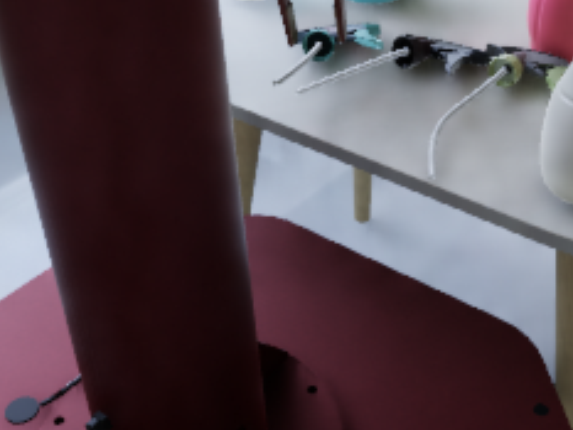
> Report the depth value at pixel <229, 377>. In mm, please. Just the number.
690
> From the camera, how far is pixel <394, 165>? In mm, please. Just the number.
811
> Of the two, pixel <333, 45> and pixel <180, 190>, which one is farther back?
pixel <333, 45>
> How far away from the viewer does pixel <23, 276> sit? In mm, please. Just the number.
1371
> By how much does the camera's distance to pixel <35, 315> exceed its distance to pixel <35, 45>? In mm, please. Just the number.
435
> How much is the distance from pixel <180, 190> to pixel <394, 165>? In mm, please. Just the number.
279
